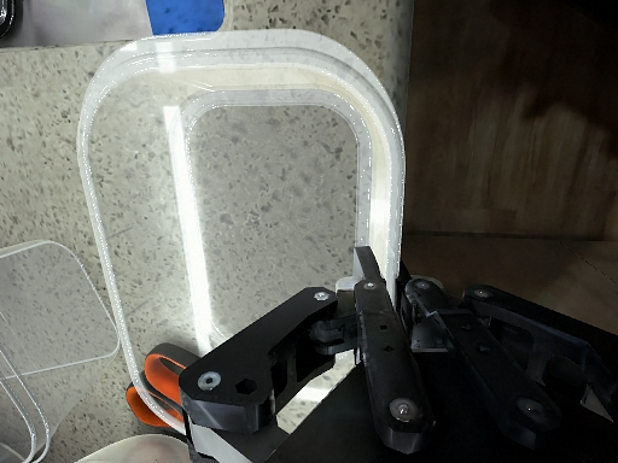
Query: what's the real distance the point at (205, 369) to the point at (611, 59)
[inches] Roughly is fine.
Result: Roughly 46 in in a straight line.
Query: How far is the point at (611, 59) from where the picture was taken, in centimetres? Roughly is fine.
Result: 85 cm.
